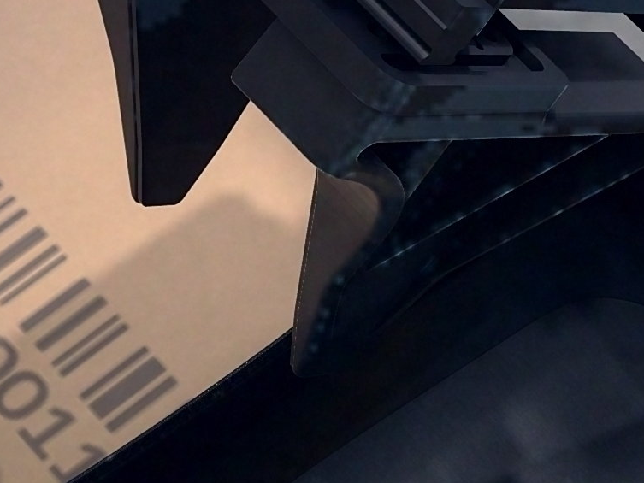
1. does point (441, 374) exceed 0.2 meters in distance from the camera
yes
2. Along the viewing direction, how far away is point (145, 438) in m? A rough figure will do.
0.54 meters
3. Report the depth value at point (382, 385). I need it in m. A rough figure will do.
0.58 meters
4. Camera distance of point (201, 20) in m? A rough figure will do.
0.50 meters
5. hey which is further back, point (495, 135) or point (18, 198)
point (18, 198)
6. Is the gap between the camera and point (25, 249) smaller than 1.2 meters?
yes
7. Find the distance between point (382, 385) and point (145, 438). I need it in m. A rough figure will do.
0.06 meters
